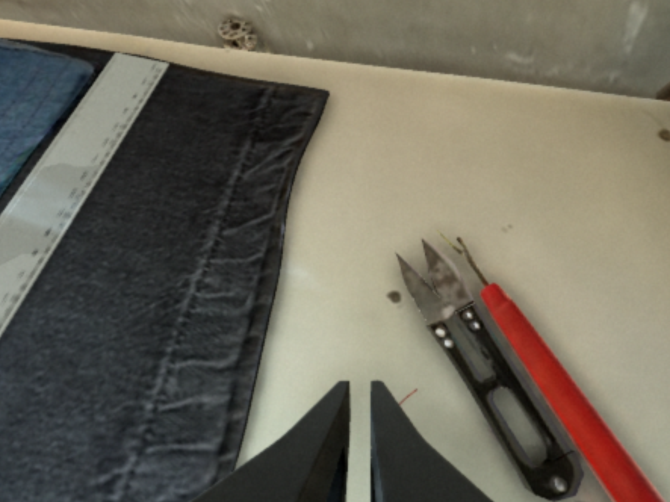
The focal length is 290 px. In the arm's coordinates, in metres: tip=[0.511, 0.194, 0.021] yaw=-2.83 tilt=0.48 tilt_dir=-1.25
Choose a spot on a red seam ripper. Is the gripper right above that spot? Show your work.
Red seam ripper: pixel (634, 484)
Where the gripper would land: (365, 378)
Error right in the image ≈ 0.092 m
Error up in the image ≈ -0.031 m
Image right, in the arm's axes = (cos(yaw), sin(yaw)) = (cos(-2.83), sin(-2.83)) = (-0.952, -0.307)
Image up, in the arm's axes = (-sin(yaw), cos(yaw)) = (0.307, -0.952)
Move = error right · image right + error up · image up = 0.092 · (-0.952, -0.307) + (-0.031) · (0.307, -0.952) = (-0.097, 0.001) m
Goal = tip + move = (0.511, 0.194) + (-0.097, 0.001) = (0.414, 0.195) m
Distance to move = √((-0.097)² + 0.001²) = 0.097 m
Lined up (within 0.02 m)? 0.097 ≥ 0.02, so no
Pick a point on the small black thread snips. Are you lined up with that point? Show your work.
Small black thread snips: pixel (564, 464)
Where the gripper would land: (365, 378)
Error right in the image ≈ 0.072 m
Error up in the image ≈ -0.026 m
Image right, in the arm's axes = (cos(yaw), sin(yaw)) = (cos(-2.83), sin(-2.83)) = (-0.952, -0.307)
Image up, in the arm's axes = (-sin(yaw), cos(yaw)) = (0.307, -0.952)
Move = error right · image right + error up · image up = 0.072 · (-0.952, -0.307) + (-0.026) · (0.307, -0.952) = (-0.077, 0.003) m
Goal = tip + move = (0.511, 0.194) + (-0.077, 0.003) = (0.434, 0.197) m
Distance to move = √((-0.077)² + 0.003²) = 0.077 m
Lined up (within 0.02 m)? 0.077 ≥ 0.02, so no
